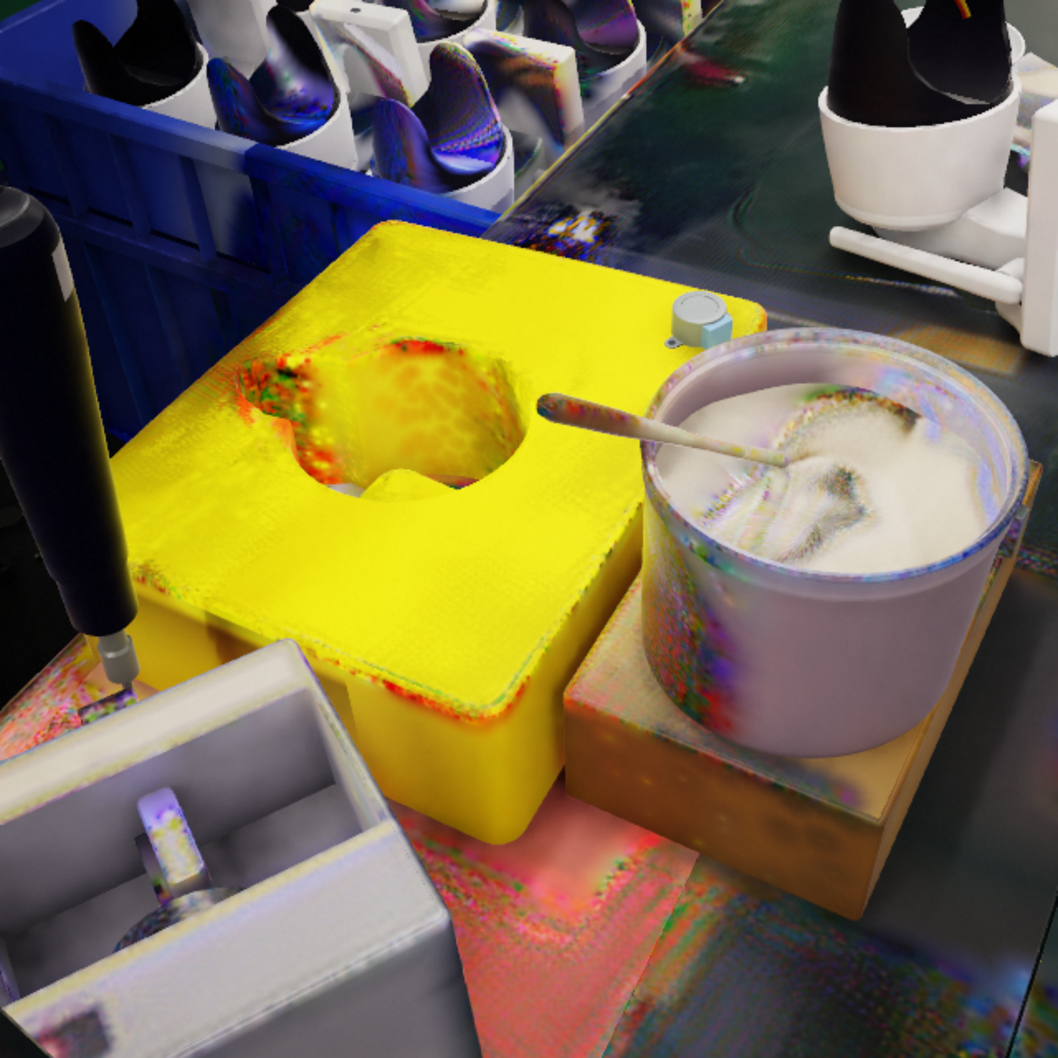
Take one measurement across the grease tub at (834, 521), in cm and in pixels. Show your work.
Real span: about 15.8 cm
Endpoints: (834, 327), (834, 756)
Span in the image = 756 - 327 = 429 px
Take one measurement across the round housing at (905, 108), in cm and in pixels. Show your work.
Real span: about 10.9 cm
Endpoints: (818, 108), (1017, 108)
Span in the image = 1017 - 818 = 199 px
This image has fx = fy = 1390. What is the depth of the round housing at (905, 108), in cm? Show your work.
Depth = focal length * real span / span in the image = 1390 * 10.9 / 199 = 76.1 cm
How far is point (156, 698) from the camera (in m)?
0.435
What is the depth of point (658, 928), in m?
0.529
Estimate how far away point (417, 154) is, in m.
1.019
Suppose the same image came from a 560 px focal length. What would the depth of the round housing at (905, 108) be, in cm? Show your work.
Depth = focal length * real span / span in the image = 560 * 10.9 / 199 = 30.7 cm
